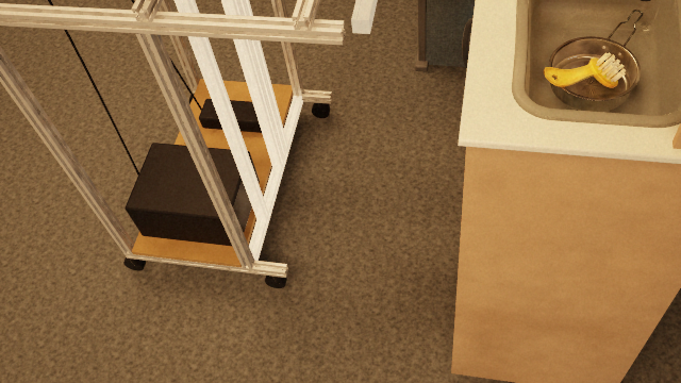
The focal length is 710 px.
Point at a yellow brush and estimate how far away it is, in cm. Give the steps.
Pixel: (608, 72)
Opposite edges: (543, 69), (625, 71)
Span in pixels = sqrt((625 - 543)^2 + (71 - 69)^2) = 82 px
True span ≈ 9.4 cm
Distance = focal length * true span / span in pixels = 710 * 9.4 / 82 = 81.4 cm
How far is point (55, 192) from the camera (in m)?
1.60
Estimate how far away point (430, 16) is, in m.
1.58
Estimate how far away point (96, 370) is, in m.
1.34
